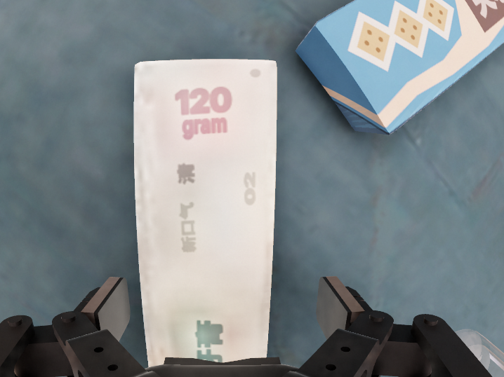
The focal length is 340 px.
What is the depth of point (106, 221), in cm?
18.0
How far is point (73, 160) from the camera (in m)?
0.17
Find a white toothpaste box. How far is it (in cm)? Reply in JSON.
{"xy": [189, 202], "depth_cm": 13.7}
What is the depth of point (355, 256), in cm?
18.6
